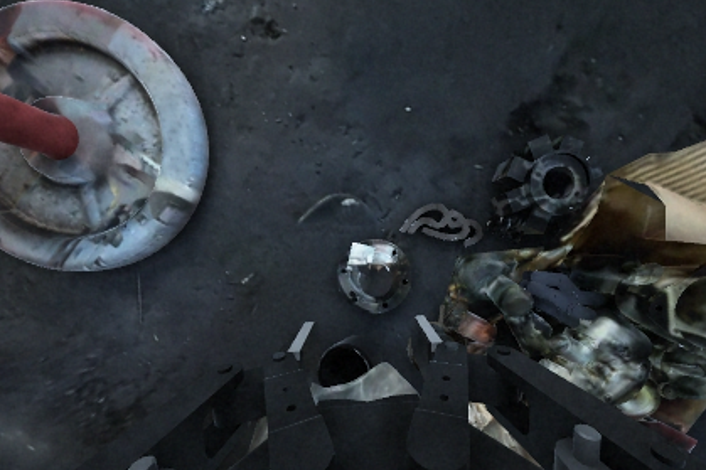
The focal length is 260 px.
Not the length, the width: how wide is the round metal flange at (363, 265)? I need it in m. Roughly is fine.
around 0.07 m
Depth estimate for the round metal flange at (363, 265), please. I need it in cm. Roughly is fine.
around 21 cm
